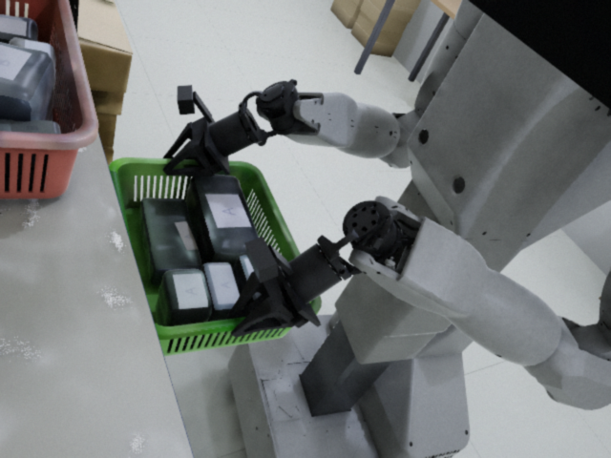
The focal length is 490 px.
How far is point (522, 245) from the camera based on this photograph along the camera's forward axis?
87.0 centimetres

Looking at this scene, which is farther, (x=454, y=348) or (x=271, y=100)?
(x=454, y=348)

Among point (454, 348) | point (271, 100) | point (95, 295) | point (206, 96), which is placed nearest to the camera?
point (95, 295)

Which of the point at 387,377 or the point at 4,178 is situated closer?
the point at 4,178

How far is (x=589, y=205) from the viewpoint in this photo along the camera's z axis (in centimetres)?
83.6

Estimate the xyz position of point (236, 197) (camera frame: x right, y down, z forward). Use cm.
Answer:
(-11.4, -5.1, 81.1)

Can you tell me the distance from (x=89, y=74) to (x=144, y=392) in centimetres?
86.7

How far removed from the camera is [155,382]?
415mm

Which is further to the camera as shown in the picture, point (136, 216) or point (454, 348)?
point (454, 348)

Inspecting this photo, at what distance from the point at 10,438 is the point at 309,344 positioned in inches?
44.45

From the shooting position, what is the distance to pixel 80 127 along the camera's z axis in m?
0.464

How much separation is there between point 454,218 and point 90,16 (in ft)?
2.970

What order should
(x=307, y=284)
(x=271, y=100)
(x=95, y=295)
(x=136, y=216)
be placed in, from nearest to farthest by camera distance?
(x=95, y=295) → (x=307, y=284) → (x=271, y=100) → (x=136, y=216)

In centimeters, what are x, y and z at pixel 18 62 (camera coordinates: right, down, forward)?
(-28.3, -16.4, 48.6)

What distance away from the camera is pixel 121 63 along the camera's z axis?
1067 millimetres

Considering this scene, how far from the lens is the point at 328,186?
8.157ft

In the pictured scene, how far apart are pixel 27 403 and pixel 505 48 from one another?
26.74 inches

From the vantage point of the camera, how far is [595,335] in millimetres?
741

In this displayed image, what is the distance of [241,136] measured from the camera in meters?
0.772

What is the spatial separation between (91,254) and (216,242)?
0.259m

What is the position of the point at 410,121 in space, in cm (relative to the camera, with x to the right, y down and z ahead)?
(22.9, -23.5, 107.7)

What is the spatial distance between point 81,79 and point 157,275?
0.977ft

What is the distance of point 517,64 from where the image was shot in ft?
2.129
